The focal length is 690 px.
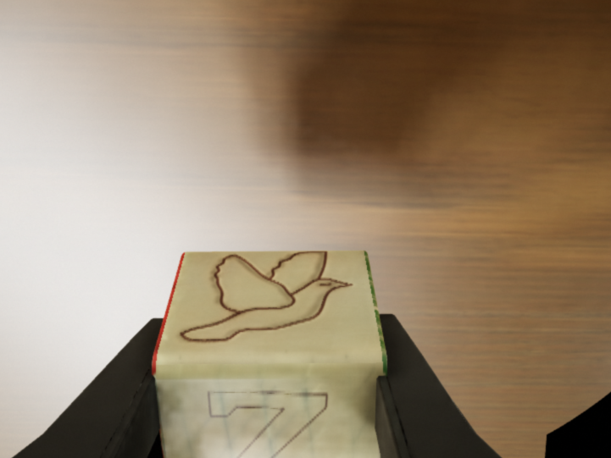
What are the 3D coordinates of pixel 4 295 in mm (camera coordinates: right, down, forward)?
(-70, 16, 160)

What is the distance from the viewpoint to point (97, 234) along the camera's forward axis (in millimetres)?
153

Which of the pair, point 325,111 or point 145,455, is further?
point 325,111

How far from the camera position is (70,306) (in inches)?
6.39

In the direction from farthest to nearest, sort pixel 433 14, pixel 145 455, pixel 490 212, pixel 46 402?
pixel 46 402
pixel 490 212
pixel 433 14
pixel 145 455

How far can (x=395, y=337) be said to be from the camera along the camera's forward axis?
10.0 cm

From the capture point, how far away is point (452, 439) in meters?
0.074

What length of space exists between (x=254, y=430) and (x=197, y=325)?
16mm

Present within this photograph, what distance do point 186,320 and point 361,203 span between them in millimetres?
65

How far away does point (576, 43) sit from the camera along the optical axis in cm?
13.4

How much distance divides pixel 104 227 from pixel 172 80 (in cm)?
3.8

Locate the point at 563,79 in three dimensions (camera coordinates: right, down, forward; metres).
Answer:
(0.051, -0.030, 0.137)

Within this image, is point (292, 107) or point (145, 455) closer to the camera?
point (145, 455)

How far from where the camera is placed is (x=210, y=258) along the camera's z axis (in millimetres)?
109

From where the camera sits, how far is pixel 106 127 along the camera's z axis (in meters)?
0.140

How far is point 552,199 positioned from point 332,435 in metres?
0.084

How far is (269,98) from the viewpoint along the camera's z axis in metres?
0.138

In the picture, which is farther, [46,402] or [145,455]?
[46,402]

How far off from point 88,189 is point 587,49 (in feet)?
0.345

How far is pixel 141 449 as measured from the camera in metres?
0.083

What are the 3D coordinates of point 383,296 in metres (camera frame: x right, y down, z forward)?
(0.018, 0.016, 0.163)

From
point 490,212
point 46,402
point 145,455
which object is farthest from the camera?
point 46,402

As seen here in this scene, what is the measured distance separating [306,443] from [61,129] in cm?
8.4
